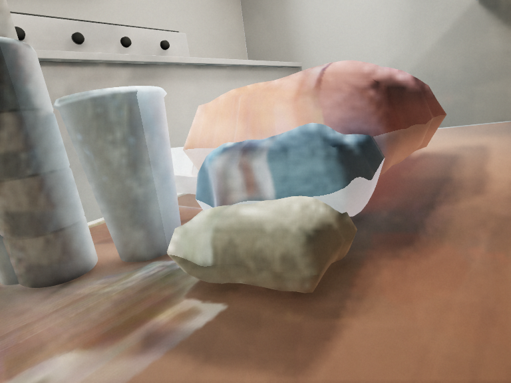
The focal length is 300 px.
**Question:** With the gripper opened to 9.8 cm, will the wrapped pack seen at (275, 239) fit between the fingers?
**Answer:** yes

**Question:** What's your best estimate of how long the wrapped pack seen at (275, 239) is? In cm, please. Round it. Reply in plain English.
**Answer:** Roughly 9 cm at its longest.

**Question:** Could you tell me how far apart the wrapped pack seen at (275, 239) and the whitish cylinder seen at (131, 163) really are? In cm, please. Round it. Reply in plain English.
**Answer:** approx 12 cm

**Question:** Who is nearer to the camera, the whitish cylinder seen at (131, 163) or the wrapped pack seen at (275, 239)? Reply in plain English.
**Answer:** Closer: the wrapped pack

